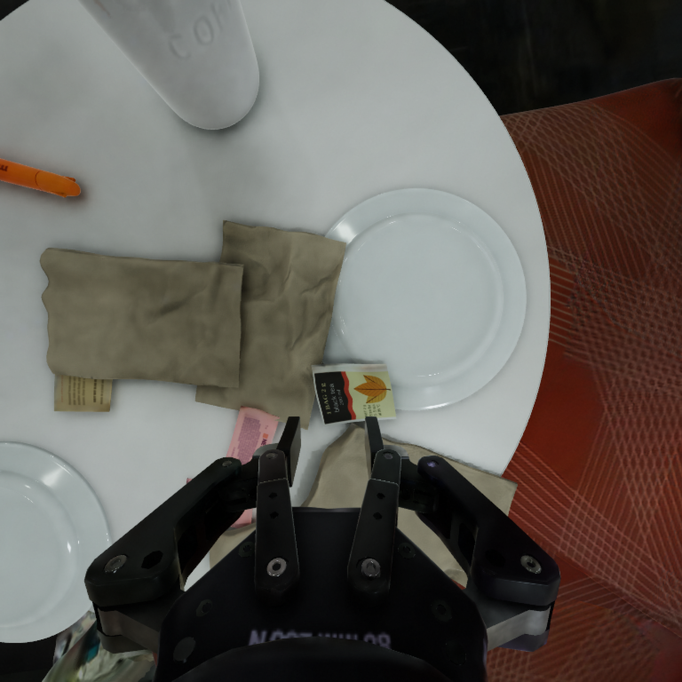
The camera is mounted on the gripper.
Q: The orange highlighter located at (x=12, y=170), the brown napkin located at (x=270, y=344): which is nearer to the fingertips?
A: It's the brown napkin that's closer.
Q: Looking down from my wrist, is the white plate located at (x=395, y=289) off to my left? (Y/N)
A: N
Q: Is the brown sugar packet located at (x=92, y=398) positioned to the left or right of the gripper in this frame?
A: Left, as far as I can tell.
Q: Fingertips to pixel (x=265, y=170), what's the distance?
A: About 22.2 cm from pixel (x=265, y=170).
Q: How big is the sideways gap from the hand to pixel (x=154, y=164), and which way?
A: Around 15.7 cm to the left.
Q: Which way to pixel (x=315, y=466) from the tool tip, left or right?
A: Pixel (x=315, y=466)? left.
